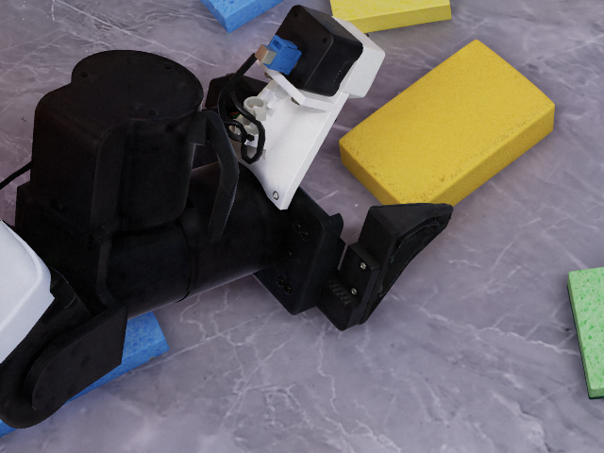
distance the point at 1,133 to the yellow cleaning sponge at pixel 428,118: 27.0 cm
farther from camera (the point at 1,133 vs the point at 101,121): the point at 1,133
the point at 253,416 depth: 67.6 cm
